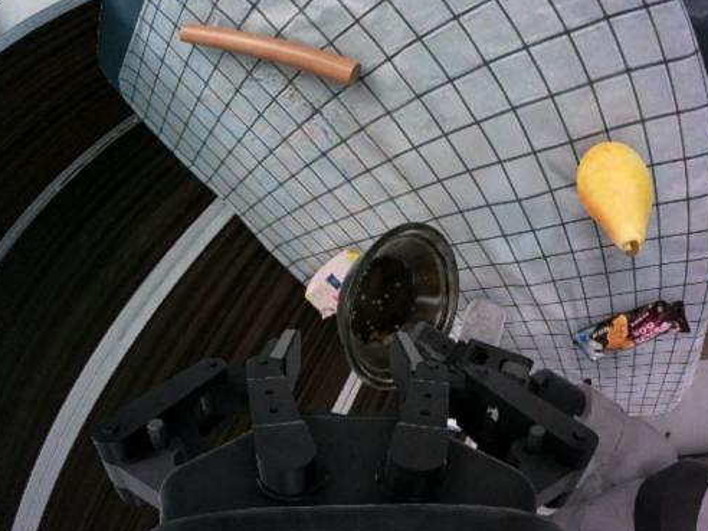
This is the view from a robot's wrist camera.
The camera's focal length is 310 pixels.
The yellow pear near (626, 200) appears at a camera distance of 0.16 metres.
The distance between the lens and pixel (420, 287) is 0.28 metres.
In this image, the brown wooden stick near (304, 55) is behind pixel (593, 428) by roughly 0.07 metres.
The estimated distance from the yellow pear near (626, 200) to the brown wooden stick near (304, 55) is 0.30 metres.
From the viewpoint of this photo, pixel (186, 197) is 0.62 metres away.
The black bowl near (406, 288) sits 0.28 metres from the camera.
